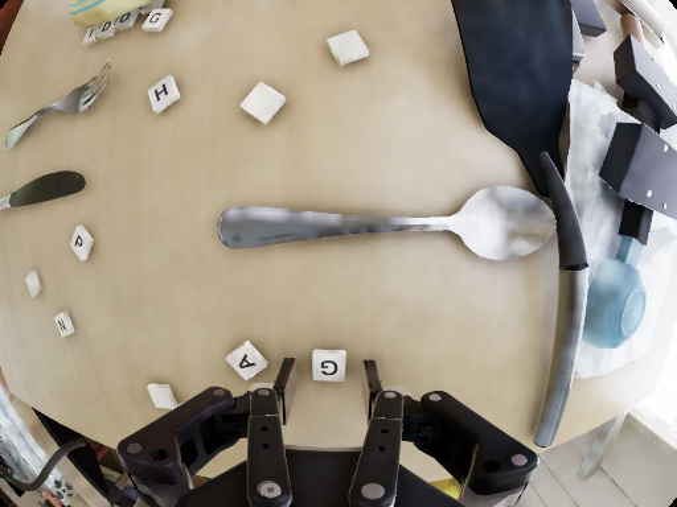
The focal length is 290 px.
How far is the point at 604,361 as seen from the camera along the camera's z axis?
0.157m

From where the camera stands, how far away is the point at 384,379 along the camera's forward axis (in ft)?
0.541

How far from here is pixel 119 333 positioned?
162 millimetres

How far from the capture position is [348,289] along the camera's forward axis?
0.518 ft

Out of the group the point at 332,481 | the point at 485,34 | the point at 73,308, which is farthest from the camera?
the point at 73,308

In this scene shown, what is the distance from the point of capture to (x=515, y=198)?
14.3 cm

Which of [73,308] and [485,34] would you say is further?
[73,308]

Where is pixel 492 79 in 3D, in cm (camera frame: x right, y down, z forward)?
(8.9, -10.0, 12.8)

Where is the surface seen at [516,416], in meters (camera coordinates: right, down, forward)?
(0.141, 0.129, 0.171)

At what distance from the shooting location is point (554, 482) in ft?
1.091

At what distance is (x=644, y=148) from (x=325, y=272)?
0.713 feet

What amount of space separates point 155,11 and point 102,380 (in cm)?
29.8

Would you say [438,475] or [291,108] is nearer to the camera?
[291,108]

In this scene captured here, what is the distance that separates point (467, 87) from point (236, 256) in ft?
0.564

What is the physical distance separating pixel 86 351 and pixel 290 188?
8.64 inches

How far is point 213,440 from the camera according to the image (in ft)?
0.324

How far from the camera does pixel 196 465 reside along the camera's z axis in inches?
3.18

